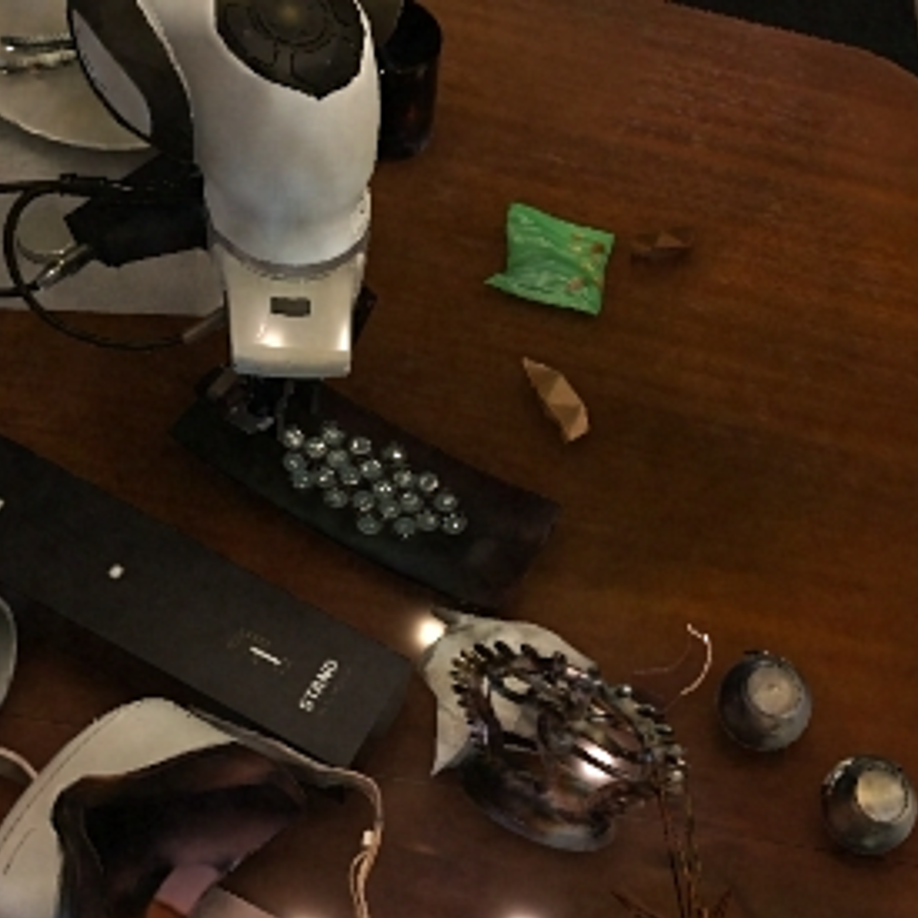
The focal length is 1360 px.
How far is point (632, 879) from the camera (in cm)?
88.5
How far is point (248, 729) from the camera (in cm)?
82.6
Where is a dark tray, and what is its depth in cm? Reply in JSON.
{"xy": [499, 552], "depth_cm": 94.1}
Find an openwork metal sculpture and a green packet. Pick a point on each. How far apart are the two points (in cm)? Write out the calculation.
Openwork metal sculpture: pixel (565, 822), depth: about 86.6 cm
Green packet: pixel (565, 258), depth: about 106.8 cm
Gap in the image plane: about 41.0 cm
Depth gap = 106.8 - 86.6 = 20.2 cm
Distance = sqrt(gap in the image plane^2 + depth gap^2) = sqrt(41.0^2 + 20.2^2) = 45.7 cm
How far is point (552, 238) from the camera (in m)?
1.074
